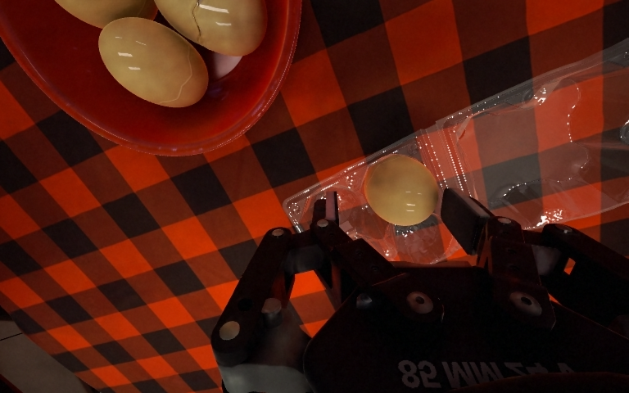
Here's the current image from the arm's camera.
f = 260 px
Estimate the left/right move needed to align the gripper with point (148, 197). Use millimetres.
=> Left: 200 millimeters
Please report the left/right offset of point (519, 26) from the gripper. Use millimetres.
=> Right: 81 millimeters
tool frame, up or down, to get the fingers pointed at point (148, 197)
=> Down
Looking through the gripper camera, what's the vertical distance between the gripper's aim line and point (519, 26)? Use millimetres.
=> Up: 100 millimeters
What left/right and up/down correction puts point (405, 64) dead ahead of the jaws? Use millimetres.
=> Right: 14 millimeters; up: 79 millimeters
